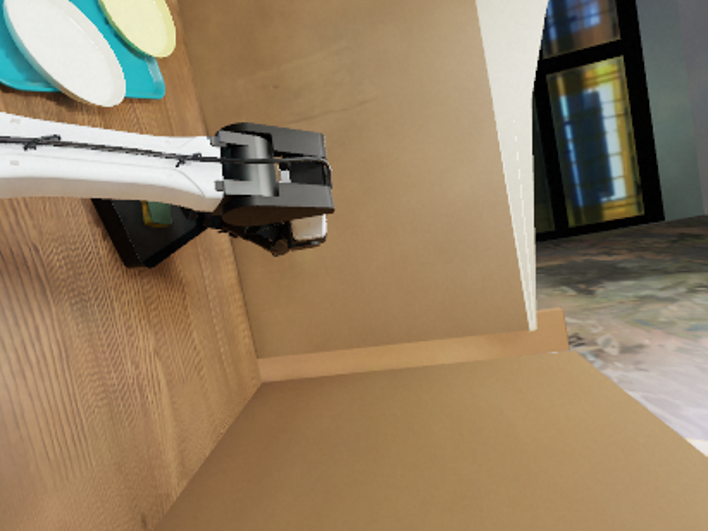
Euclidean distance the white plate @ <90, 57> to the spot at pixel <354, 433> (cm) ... 86.1
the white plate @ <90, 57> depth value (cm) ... 54.7
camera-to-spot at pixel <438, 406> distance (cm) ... 77.4
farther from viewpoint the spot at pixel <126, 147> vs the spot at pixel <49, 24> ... spot at pixel <49, 24>
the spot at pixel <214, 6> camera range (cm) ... 89.0
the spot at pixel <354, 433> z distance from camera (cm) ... 72.7
